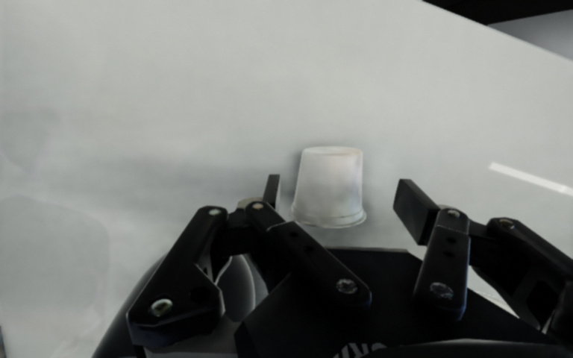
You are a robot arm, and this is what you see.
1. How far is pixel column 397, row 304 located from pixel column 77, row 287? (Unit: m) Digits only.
0.302
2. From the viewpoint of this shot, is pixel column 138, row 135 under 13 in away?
yes
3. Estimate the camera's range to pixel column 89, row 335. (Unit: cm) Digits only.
28.3
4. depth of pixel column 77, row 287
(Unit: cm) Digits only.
25.4
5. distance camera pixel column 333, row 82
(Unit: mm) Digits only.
172
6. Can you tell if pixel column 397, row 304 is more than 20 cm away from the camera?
no
